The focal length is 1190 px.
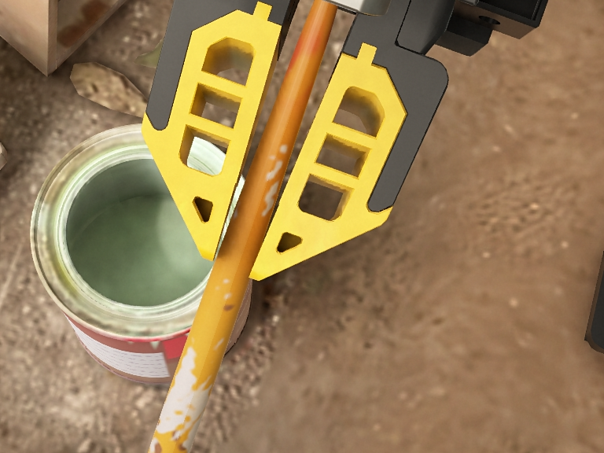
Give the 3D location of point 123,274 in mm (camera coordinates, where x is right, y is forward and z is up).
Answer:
(-112, 745, -30)

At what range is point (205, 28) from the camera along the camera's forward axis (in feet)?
0.898

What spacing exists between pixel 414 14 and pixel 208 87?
52mm

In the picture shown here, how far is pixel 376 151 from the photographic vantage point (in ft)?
0.918

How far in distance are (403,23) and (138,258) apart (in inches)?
19.66

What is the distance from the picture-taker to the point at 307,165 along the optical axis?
0.928 feet

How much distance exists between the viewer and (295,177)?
0.284 meters

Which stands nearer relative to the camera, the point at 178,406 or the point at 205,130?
the point at 205,130

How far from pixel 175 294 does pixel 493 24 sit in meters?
0.465

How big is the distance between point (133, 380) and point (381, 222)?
0.491m

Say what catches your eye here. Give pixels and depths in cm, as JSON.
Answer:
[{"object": "flat brown leaf", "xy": [113, 93], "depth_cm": 80.1}, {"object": "paintbrush", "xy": [237, 263], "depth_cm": 30.4}]

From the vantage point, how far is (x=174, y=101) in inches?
11.03

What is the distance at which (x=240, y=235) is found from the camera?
0.300m

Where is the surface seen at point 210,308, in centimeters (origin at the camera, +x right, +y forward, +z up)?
(-2.4, 31.2, -2.1)

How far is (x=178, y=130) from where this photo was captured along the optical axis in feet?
0.927

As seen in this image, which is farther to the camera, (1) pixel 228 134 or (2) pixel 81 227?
(2) pixel 81 227

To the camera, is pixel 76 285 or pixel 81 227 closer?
pixel 76 285

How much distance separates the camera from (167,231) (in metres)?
0.754
